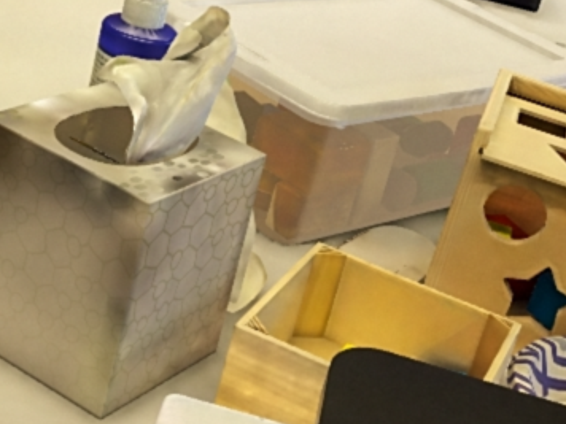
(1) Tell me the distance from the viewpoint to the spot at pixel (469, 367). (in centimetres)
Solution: approx. 83.1 cm
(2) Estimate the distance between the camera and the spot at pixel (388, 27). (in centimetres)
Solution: approx. 109.1 cm
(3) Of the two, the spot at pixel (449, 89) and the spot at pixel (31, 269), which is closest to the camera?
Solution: the spot at pixel (31, 269)
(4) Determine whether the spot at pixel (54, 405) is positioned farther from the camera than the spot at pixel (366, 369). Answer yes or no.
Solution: yes
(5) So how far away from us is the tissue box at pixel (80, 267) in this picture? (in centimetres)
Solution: approx. 71.0 cm
